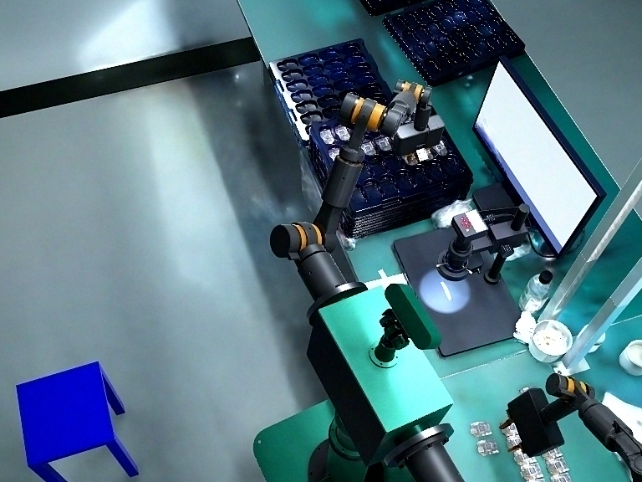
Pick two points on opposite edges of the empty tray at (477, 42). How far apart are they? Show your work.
True size ~ 40.1 cm
Edge pixels: (403, 53), (501, 17)
Apparent size = sqrt((501 - 403)**2 + (53 - 17)**2) = 104 px
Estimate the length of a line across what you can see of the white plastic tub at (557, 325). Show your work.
True size ~ 11.9 cm
Edge pixels: (545, 362), (556, 321)
Apparent size = sqrt((556 - 545)**2 + (362 - 321)**2) = 42 px
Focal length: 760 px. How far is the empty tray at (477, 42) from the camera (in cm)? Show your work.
Distance = focal length * true size / apparent size = 760 * 40.1 / 104 = 293.0 cm
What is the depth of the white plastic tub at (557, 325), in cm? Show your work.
Distance = focal length * true size / apparent size = 760 * 11.9 / 42 = 215.3 cm
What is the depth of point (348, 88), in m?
2.710
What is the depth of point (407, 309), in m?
1.551
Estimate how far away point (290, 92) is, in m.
2.691
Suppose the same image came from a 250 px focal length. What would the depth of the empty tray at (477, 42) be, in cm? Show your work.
Distance = focal length * true size / apparent size = 250 * 40.1 / 104 = 96.4 cm
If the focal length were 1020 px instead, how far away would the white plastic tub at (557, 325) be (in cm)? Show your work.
Distance = focal length * true size / apparent size = 1020 * 11.9 / 42 = 289.0 cm
